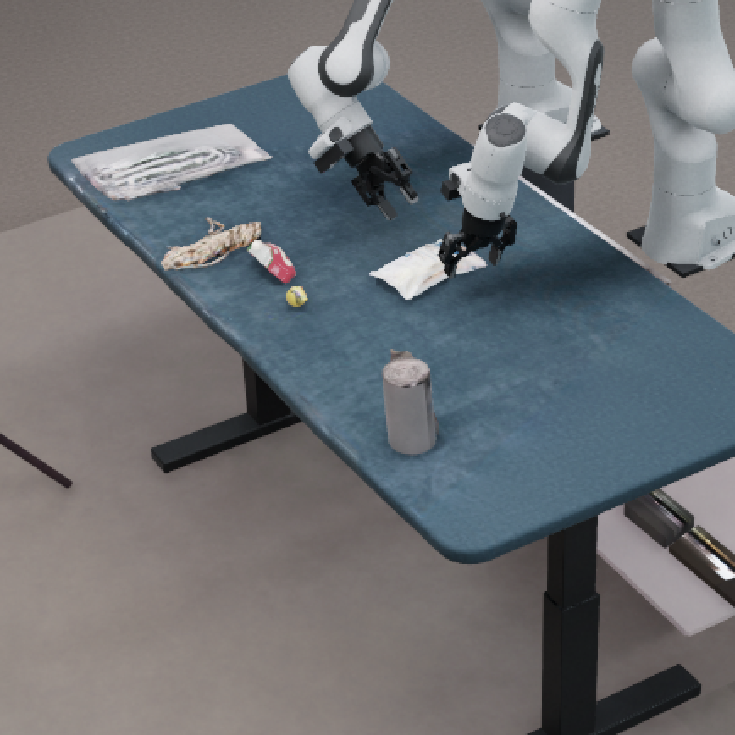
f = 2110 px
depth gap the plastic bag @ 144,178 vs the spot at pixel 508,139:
2.0ft
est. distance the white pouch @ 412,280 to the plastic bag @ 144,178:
2.2ft
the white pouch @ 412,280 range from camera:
12.4ft
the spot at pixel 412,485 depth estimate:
11.0ft
